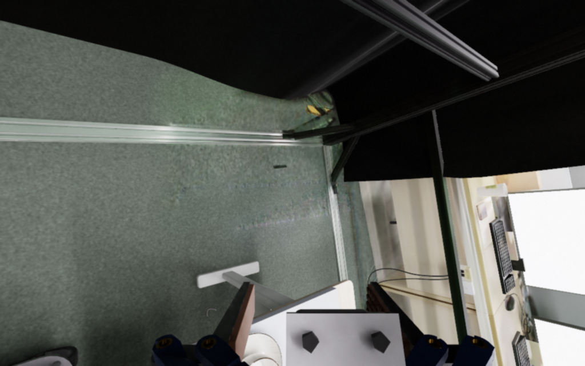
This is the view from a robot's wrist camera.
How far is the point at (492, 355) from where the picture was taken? Roughly 3.6 inches
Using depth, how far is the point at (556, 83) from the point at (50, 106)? Roughly 77.3 inches
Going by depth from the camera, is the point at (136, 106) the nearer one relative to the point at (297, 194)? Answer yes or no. Yes
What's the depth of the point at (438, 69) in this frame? Roughly 49.9 inches
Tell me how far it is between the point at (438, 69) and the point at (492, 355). Roughly 60.3 inches
